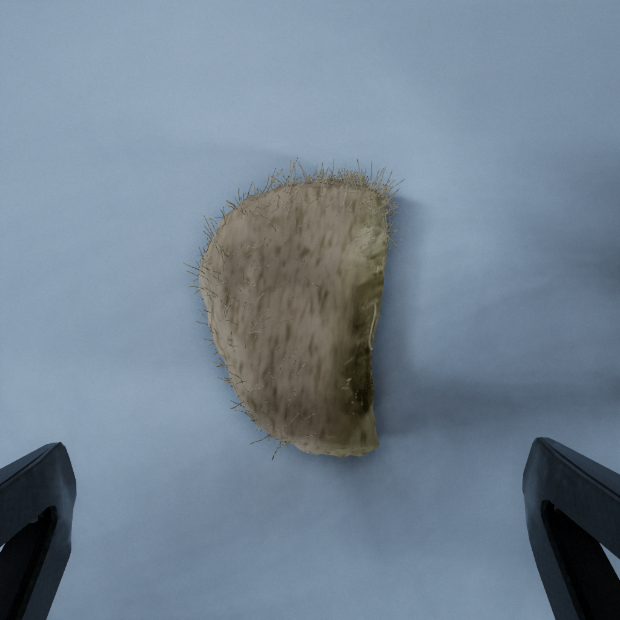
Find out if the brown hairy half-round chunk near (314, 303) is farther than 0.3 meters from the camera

no

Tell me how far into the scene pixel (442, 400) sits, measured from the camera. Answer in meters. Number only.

0.162

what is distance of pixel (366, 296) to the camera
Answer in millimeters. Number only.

144

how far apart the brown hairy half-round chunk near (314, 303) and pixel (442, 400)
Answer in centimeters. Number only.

6.3

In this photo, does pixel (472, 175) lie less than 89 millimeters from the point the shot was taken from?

no

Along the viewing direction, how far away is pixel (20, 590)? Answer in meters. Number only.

0.078

